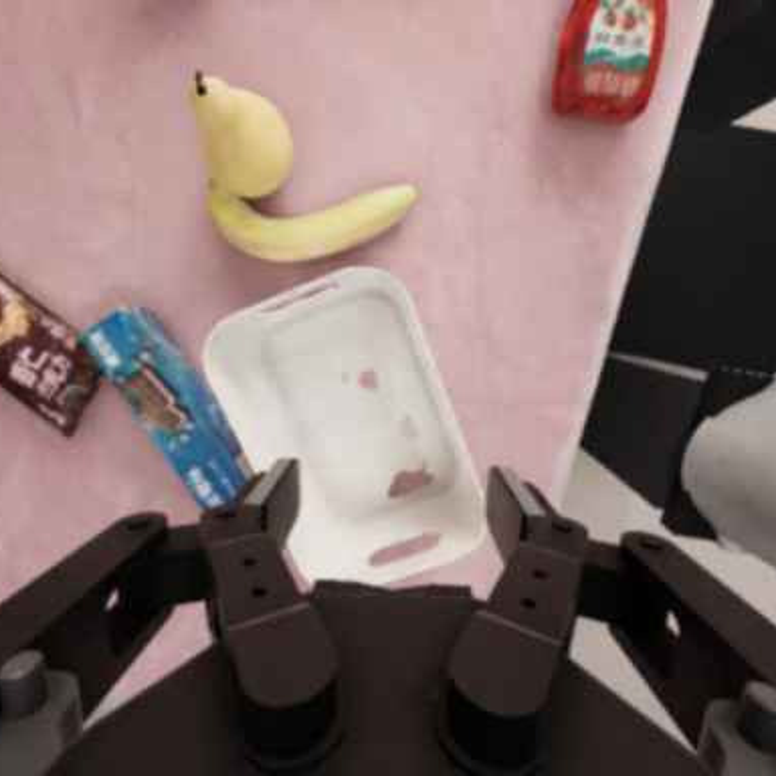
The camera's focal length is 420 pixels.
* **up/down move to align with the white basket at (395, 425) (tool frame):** Down 0.06 m.
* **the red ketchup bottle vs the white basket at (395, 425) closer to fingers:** The white basket.
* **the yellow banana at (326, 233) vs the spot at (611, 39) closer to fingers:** The yellow banana.
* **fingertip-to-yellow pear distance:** 0.30 m.
